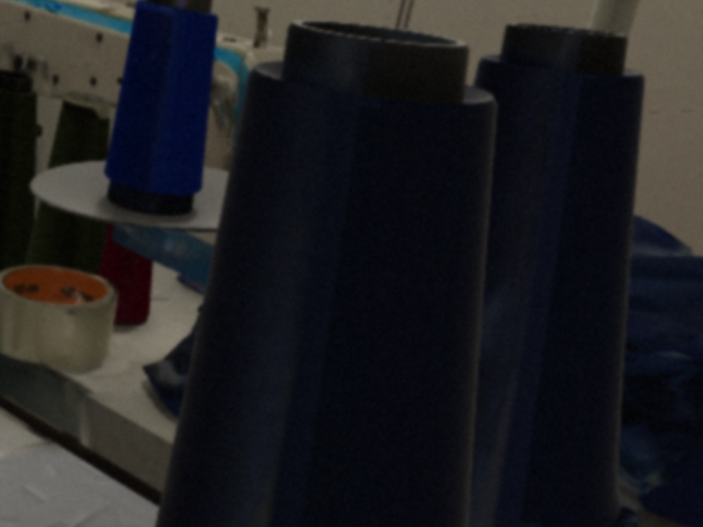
Query: How far does the point at [119, 8] lie from the point of view of this shot? (in cm) Digits only.
Result: 109.8
Query: How much distance separates the camera from the navy thread cone at [341, 150]? (in cm) Digits only.
Result: 17.9
Query: Tell me if the clear tape roll at [30, 326] is nearer to the camera than 33 centimetres. Yes or no?
Result: no
Query: Which one is closer up, the point at [590, 156] or the point at [641, 359]?
Result: point at [590, 156]
Query: What's the distance to the bright blue thread cone at [134, 171] from the camera position? (in cm) Digits only.
Result: 52.1
Query: How far away does the point at [687, 302] sit from the point where this was shot? (in cm) Digits only.
Result: 61.0
Query: If I'm looking through this camera, how far away is the point at [425, 178]? (in cm) Digits only.
Result: 18.2
